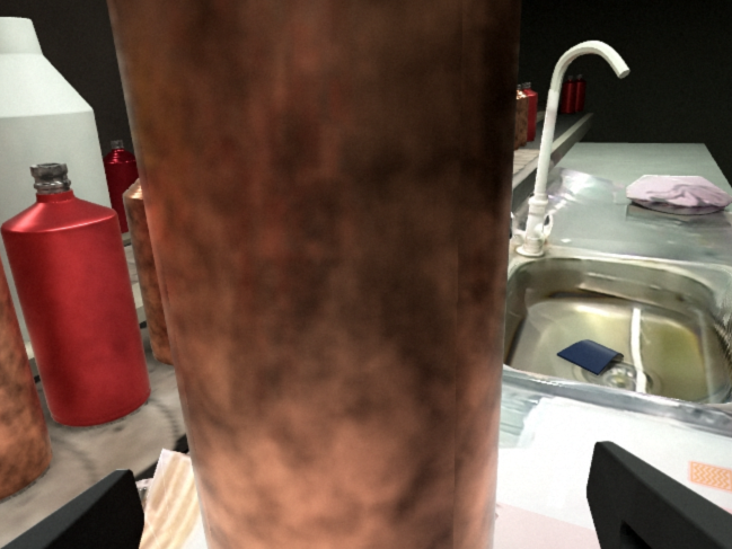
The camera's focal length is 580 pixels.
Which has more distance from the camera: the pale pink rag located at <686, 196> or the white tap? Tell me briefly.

I think the pale pink rag.

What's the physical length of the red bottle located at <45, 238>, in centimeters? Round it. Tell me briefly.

I'd put the red bottle located at <45, 238> at 20 cm.

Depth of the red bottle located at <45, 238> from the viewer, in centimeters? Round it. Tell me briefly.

I'd say 41 cm.

